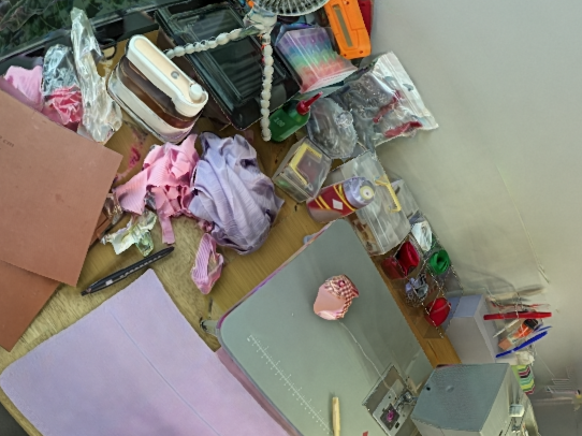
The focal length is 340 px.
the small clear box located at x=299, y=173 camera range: 53 cm
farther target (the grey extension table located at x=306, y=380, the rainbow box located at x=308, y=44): the rainbow box
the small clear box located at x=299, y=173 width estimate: 8 cm
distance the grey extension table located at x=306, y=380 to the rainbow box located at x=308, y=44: 49 cm
